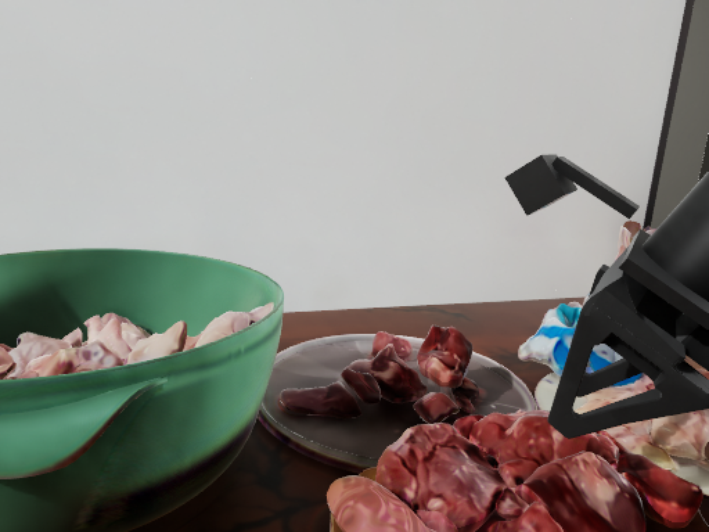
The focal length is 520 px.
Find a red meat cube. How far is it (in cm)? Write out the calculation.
Pixel: (442, 408)
Edges: (419, 416), (450, 398)
Size in the image = sqrt((450 - 419)^2 + (416 - 398)^2) = 36 px
Physical size: about 3.2 cm
Distance from the camera = focal length * physical size / size in the image = 520 * 3.2 / 36 = 46.2 cm
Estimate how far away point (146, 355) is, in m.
0.33
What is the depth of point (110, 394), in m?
0.24
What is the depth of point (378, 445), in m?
0.43
